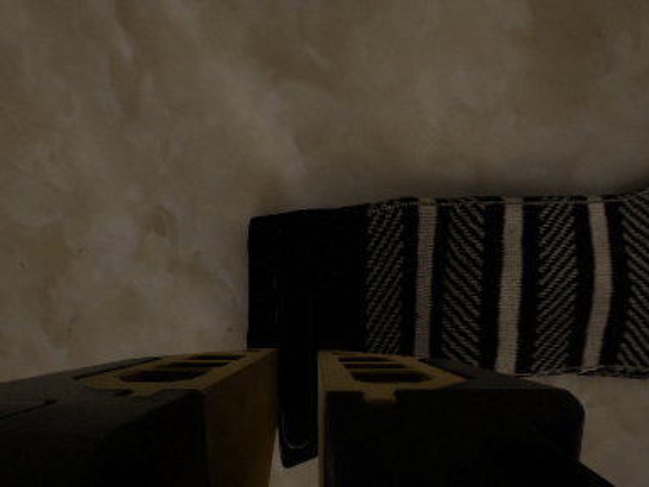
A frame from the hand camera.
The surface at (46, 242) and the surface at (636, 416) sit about 0.310 m from each other.
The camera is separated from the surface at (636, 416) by 0.180 m.
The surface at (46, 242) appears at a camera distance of 0.168 m.
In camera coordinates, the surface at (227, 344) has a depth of 0.175 m.
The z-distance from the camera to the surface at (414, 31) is 0.152 m.
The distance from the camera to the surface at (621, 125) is 0.158 m.
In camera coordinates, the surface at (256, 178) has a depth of 0.163 m.
